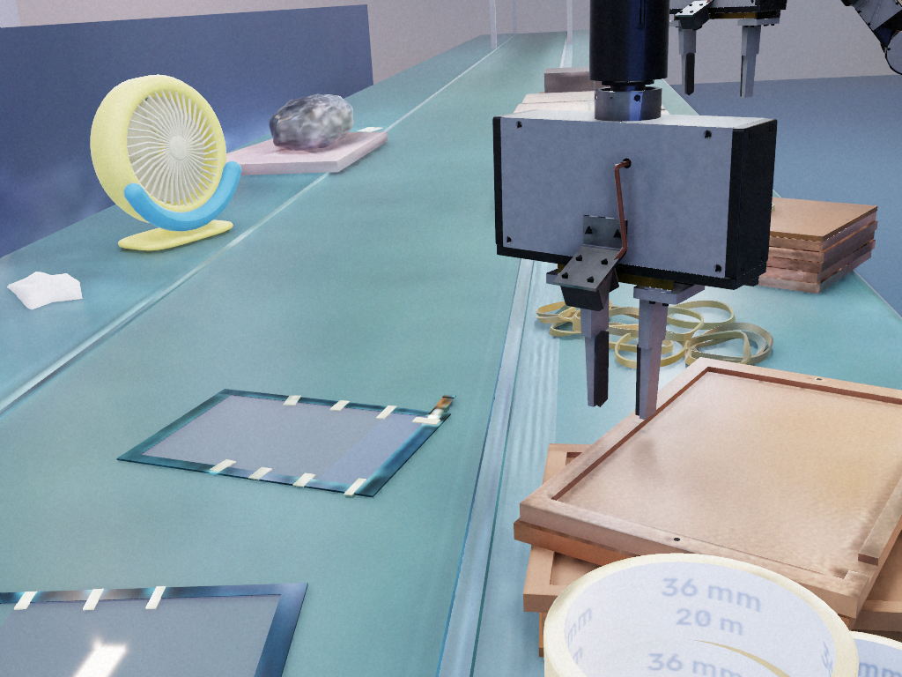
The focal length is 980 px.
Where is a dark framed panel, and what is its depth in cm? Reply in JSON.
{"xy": [303, 428], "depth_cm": 78.1}
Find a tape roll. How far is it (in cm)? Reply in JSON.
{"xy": [613, 592], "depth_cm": 31.0}
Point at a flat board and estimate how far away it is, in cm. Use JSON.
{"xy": [805, 224], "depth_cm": 106.4}
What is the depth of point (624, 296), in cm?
105.7
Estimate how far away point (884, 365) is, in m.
0.83
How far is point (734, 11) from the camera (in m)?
1.07
